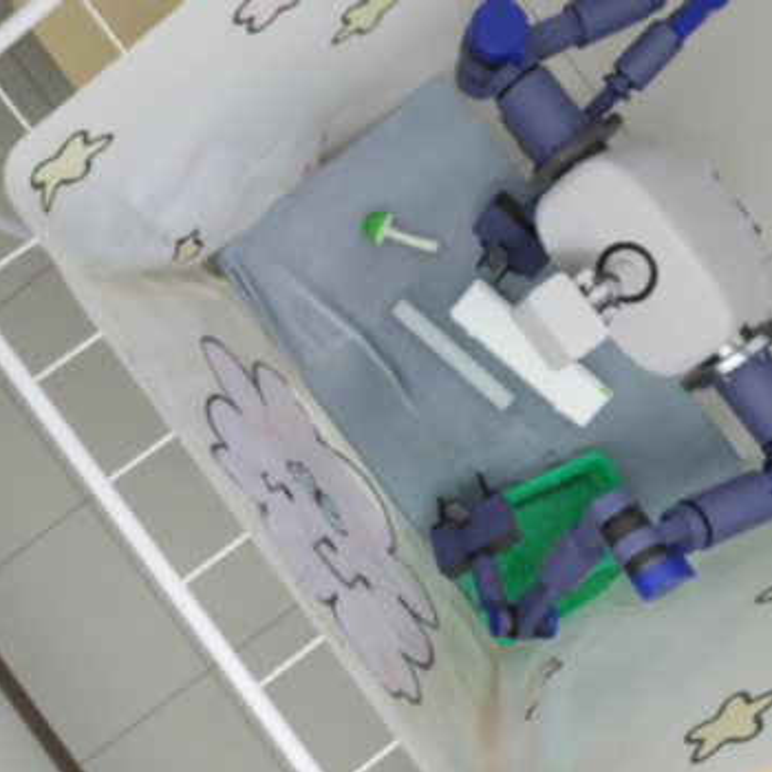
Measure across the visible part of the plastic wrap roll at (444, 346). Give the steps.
Actual size ~ 29.8 cm
Edge pixels: (397, 304), (509, 404)
Size in the image = sqrt((509 - 397)**2 + (404 - 304)**2) = 150 px
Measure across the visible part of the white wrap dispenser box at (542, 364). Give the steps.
Actual size ~ 34.4 cm
Edge pixels: (461, 295), (597, 412)
Size in the image = sqrt((597 - 461)**2 + (412 - 295)**2) = 179 px
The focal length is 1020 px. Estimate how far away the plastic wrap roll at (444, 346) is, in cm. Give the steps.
Depth = focal length * actual size / size in the image = 1020 * 29.8 / 150 = 202.6 cm
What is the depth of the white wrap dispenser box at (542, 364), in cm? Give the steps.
Depth = focal length * actual size / size in the image = 1020 * 34.4 / 179 = 196.0 cm
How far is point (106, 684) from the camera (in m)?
2.939
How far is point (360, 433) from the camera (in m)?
2.094
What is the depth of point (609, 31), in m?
1.625
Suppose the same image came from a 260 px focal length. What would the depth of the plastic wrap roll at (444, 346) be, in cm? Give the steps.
Depth = focal length * actual size / size in the image = 260 * 29.8 / 150 = 51.7 cm
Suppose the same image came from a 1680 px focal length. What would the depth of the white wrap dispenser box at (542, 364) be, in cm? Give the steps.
Depth = focal length * actual size / size in the image = 1680 * 34.4 / 179 = 322.9 cm
